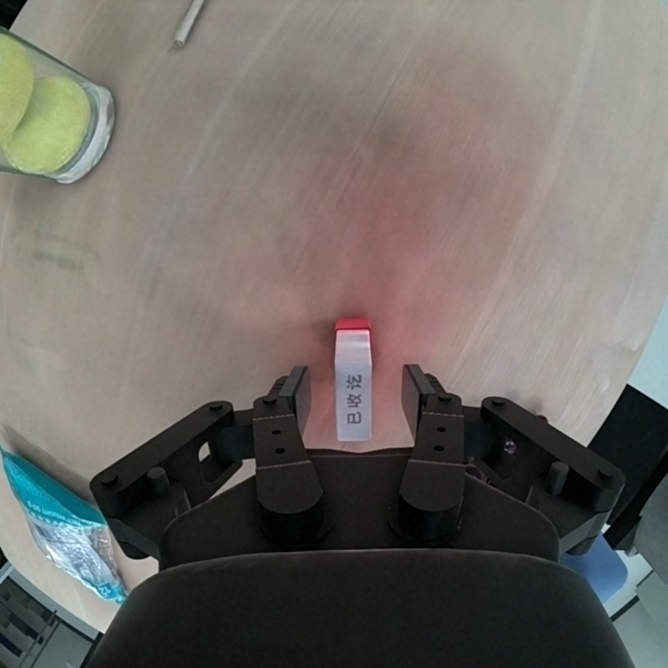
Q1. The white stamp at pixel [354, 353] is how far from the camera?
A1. About 12.6 cm

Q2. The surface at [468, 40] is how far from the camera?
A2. About 13.0 cm

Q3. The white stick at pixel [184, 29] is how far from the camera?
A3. About 12.7 cm

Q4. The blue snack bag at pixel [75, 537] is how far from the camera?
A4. About 21.9 cm

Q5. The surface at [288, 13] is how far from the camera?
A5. About 13.0 cm

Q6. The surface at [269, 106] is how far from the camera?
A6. About 14.9 cm

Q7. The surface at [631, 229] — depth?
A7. About 15.2 cm

